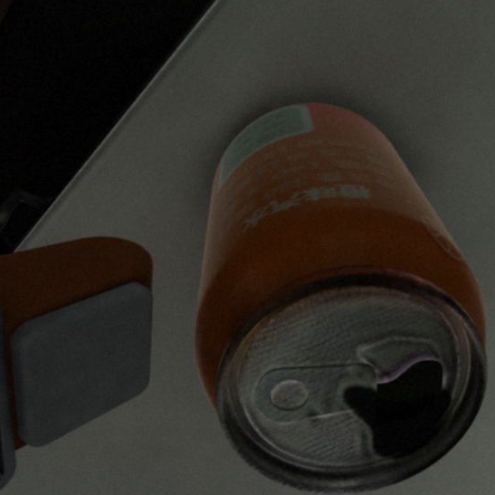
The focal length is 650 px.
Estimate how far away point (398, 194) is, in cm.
14.6
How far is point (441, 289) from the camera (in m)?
0.125
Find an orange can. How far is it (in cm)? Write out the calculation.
Location: (293, 358)
Edges: (198, 298), (483, 298)
Apparent size = 483 - 198 = 285 px
Real size ≈ 5.9 cm
Depth = focal length × real size / apparent size = 650 × 5.9 / 285 = 13.5 cm
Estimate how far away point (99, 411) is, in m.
0.110
